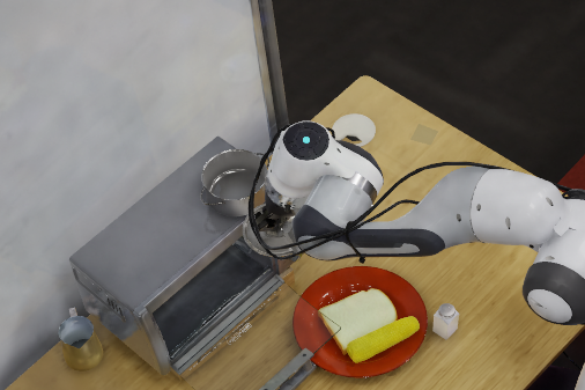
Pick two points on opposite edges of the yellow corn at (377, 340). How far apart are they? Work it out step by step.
Real size ≈ 14.7 cm
Endpoints: (348, 355), (418, 322)
Size in pixels = √((418 - 348)² + (355 - 322)²) = 77 px
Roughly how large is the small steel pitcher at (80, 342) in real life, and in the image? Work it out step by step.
Real size ≈ 12.4 cm
Endpoints: (71, 307), (87, 370)
Size in pixels = √((87 - 71)² + (370 - 307)²) = 65 px
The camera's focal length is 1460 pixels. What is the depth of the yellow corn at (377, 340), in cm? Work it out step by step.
Distance from the camera = focal length · real size / size in pixels = 1460 · 14.7 / 77 = 278.7 cm
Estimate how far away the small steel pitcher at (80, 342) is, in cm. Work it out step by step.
Distance from the camera = focal length · real size / size in pixels = 1460 · 12.4 / 65 = 278.5 cm
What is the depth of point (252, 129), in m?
3.11
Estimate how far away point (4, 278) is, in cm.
272.1
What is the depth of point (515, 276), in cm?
285.3
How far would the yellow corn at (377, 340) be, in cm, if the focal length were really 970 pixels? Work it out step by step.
Distance from the camera = focal length · real size / size in pixels = 970 · 14.7 / 77 = 185.2 cm
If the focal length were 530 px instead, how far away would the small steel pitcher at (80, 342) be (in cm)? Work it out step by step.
Distance from the camera = focal length · real size / size in pixels = 530 · 12.4 / 65 = 101.1 cm
